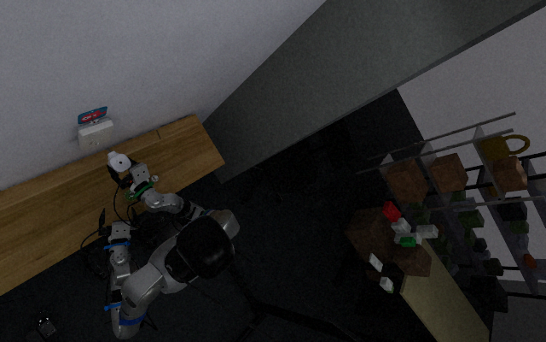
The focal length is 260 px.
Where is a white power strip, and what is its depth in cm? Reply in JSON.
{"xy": [101, 134], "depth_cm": 77.8}
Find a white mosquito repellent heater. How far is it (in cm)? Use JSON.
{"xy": [114, 156], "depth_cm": 81.7}
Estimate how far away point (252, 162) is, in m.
1.628
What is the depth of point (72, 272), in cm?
139.9
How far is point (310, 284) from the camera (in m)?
2.316
